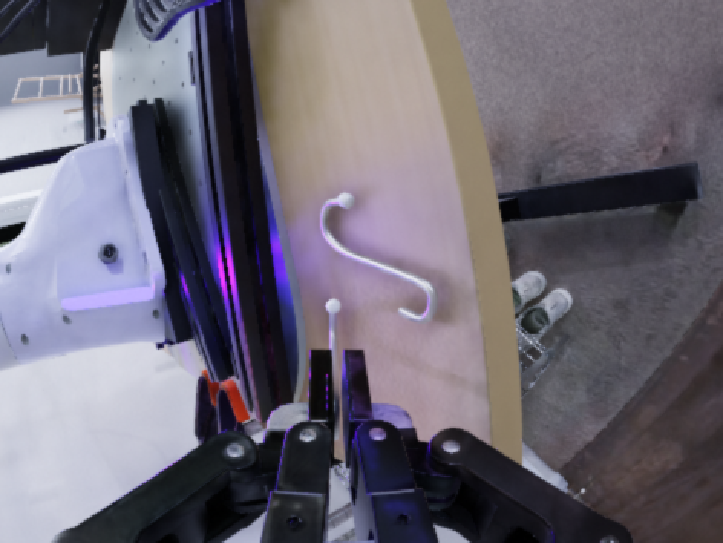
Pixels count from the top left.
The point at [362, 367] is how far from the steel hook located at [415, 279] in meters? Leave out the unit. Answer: 0.040
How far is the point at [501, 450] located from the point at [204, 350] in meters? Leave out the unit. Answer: 0.236
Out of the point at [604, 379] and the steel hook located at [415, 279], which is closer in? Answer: steel hook located at [415, 279]
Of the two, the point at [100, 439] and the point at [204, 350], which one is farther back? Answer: point at [100, 439]
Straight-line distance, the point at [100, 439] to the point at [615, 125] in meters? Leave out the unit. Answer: 1.504
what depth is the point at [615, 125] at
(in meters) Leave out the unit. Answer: 0.821
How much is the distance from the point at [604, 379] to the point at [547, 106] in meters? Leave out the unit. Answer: 0.724
